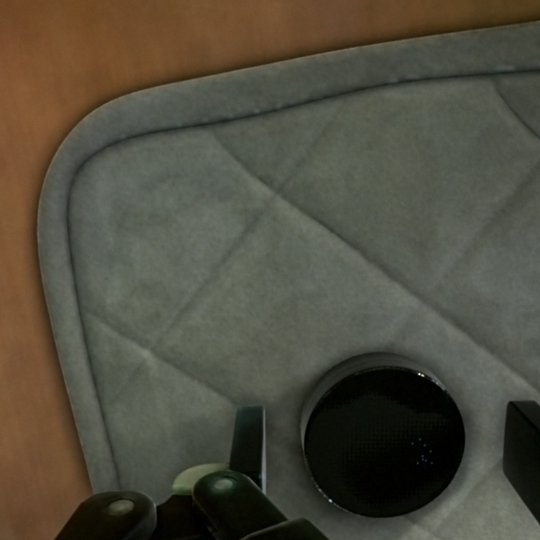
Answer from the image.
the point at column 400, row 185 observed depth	163 mm
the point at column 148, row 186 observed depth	163 mm
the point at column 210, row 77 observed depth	160 mm
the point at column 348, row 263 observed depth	167 mm
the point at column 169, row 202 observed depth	163 mm
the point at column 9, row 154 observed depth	169 mm
